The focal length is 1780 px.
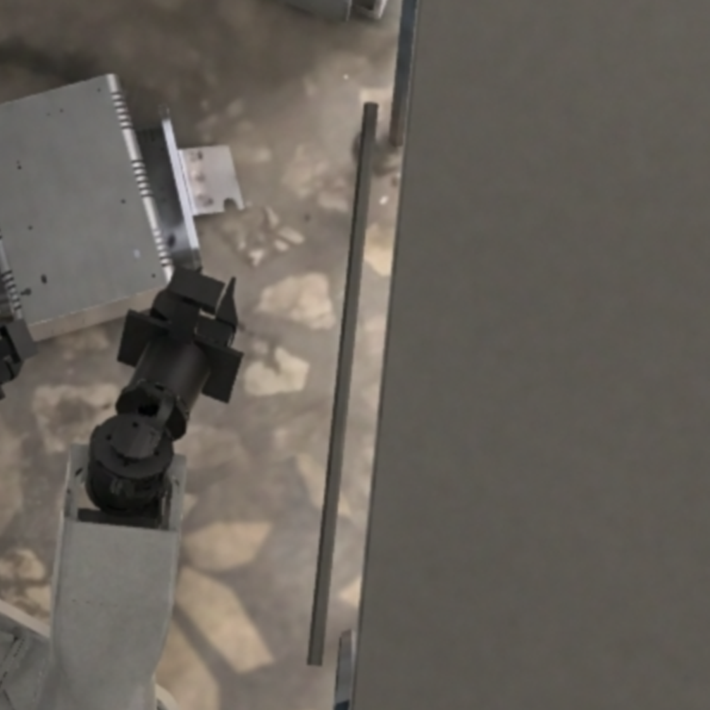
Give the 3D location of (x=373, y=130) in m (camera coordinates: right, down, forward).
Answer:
(0.020, -0.247, 1.950)

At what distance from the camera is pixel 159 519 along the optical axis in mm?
1414

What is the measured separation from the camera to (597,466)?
4.195 feet

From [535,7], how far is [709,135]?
0.522ft

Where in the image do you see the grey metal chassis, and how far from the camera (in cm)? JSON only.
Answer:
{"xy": [76, 154], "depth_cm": 198.5}

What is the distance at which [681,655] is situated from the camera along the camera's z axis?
126.3cm

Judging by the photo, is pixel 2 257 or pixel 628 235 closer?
pixel 628 235

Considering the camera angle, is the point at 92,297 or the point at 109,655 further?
the point at 92,297

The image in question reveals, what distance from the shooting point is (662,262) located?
1.303m

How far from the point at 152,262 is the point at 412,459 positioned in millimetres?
771

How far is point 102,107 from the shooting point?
6.542 feet

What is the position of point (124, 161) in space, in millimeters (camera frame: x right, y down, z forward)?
(-259, -218, 1987)

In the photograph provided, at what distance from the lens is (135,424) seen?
138.4 cm

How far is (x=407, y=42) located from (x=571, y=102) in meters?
0.373

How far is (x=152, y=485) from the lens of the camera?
138.1 centimetres

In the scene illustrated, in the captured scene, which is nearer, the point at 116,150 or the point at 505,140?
the point at 505,140

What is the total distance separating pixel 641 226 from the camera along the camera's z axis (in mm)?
1306

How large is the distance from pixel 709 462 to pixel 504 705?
0.227 metres
